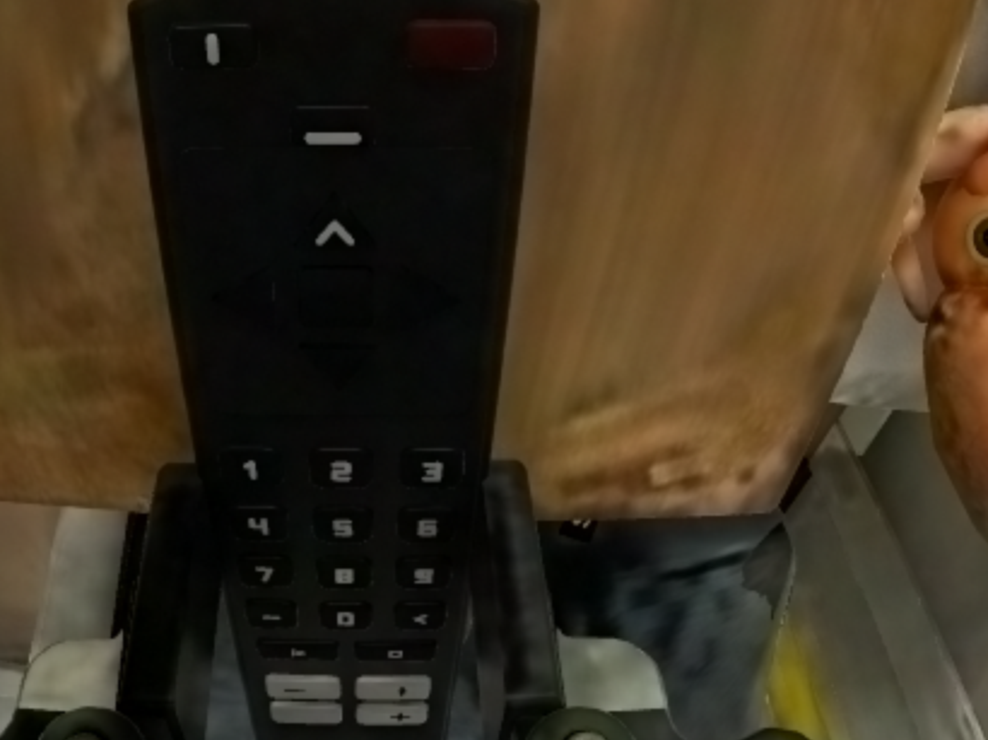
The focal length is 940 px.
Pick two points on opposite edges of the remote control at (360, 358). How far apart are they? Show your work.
True span ≈ 3.6 cm
Edge pixels: (173, 342), (500, 371)
Apparent span = sqrt((500 - 173)^2 + (371 - 342)^2) = 328 px
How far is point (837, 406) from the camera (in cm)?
153.5
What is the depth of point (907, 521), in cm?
131.6
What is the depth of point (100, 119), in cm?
16.1
